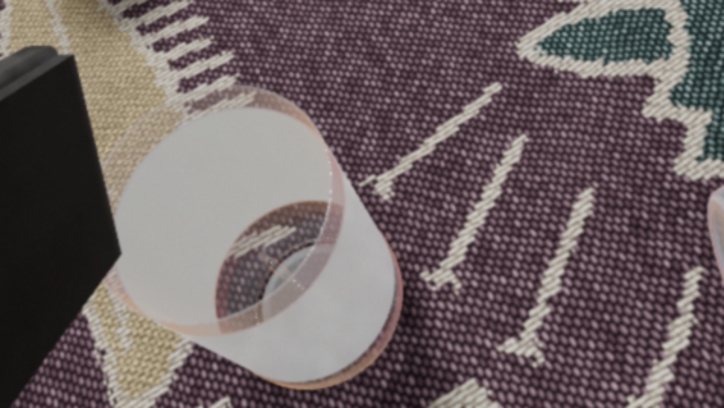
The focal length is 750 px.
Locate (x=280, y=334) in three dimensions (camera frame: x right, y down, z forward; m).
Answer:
(-0.019, 0.031, 0.180)

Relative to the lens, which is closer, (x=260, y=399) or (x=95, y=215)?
(x=95, y=215)

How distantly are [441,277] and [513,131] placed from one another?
60mm

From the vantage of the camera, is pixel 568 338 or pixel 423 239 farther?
pixel 423 239

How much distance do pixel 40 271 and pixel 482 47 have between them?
225mm

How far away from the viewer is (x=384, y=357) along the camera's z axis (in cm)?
24.3

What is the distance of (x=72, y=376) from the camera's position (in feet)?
0.876

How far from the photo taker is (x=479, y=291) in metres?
0.246

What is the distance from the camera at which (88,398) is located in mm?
262

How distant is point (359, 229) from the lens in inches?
7.49

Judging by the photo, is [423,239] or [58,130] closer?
[58,130]

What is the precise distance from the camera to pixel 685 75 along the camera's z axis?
0.257m

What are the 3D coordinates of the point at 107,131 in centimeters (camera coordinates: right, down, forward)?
(-10.3, -2.9, 30.7)

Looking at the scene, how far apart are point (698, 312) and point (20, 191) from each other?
0.674 feet

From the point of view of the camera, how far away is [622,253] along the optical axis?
0.785ft

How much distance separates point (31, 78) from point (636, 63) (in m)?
0.228

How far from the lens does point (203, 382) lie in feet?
0.837

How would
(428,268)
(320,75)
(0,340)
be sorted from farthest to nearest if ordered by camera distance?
(320,75)
(428,268)
(0,340)

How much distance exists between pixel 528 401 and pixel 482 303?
0.111ft

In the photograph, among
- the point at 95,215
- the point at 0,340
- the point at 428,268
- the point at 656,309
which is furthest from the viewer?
the point at 428,268

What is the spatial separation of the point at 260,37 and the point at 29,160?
0.774ft

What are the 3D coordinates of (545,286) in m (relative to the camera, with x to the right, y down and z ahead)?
(0.060, 0.027, 0.241)

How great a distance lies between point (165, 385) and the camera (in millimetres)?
258
